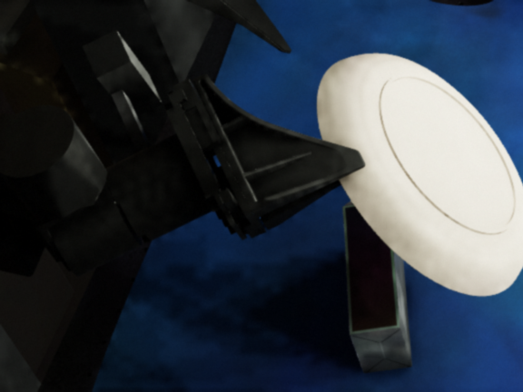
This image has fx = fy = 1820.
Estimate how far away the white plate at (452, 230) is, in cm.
125.0
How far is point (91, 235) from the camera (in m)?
1.189
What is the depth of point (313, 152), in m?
1.199
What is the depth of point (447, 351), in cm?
139.9
